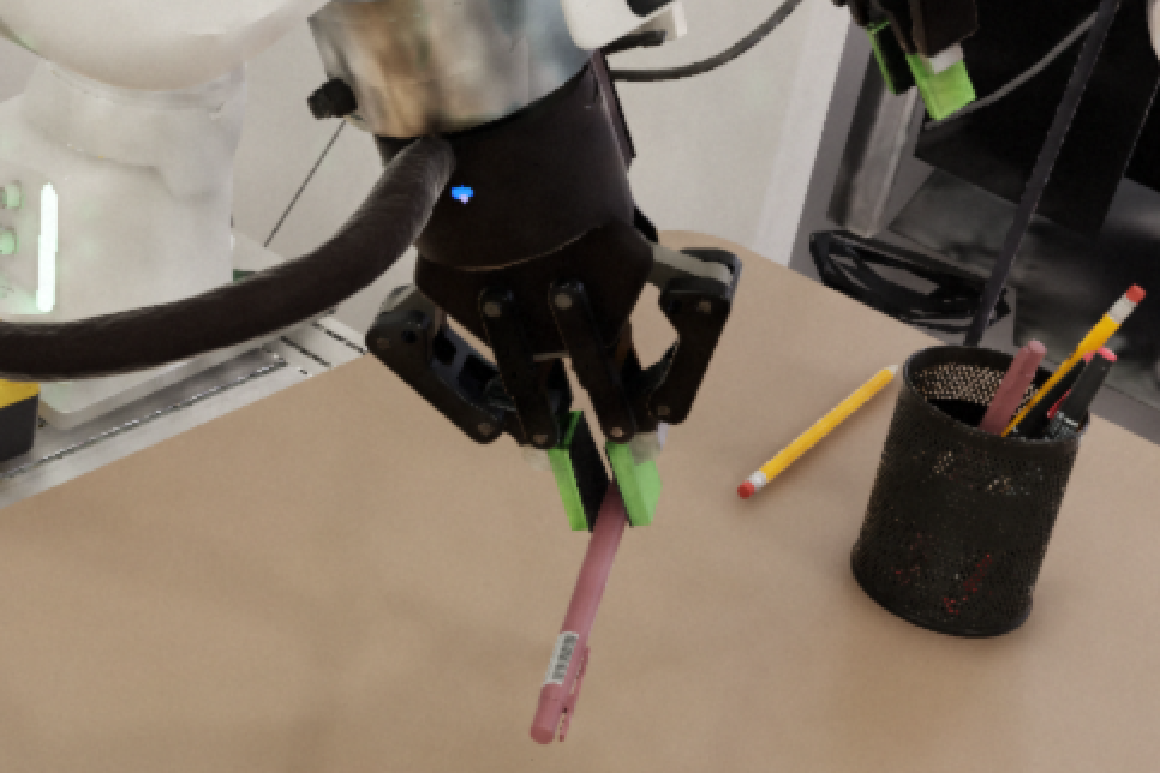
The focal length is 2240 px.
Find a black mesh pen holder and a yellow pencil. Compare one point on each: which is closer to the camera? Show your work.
Black mesh pen holder: pixel (913, 428), depth ≈ 95.7 cm
Yellow pencil: pixel (776, 464), depth ≈ 106.4 cm
Compare the depths: 95.7 < 106.4
Closer: black mesh pen holder
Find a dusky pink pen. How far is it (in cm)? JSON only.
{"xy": [601, 565], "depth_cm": 76.2}
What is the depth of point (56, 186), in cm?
125.8
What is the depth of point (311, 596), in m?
0.909
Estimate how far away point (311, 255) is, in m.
0.626
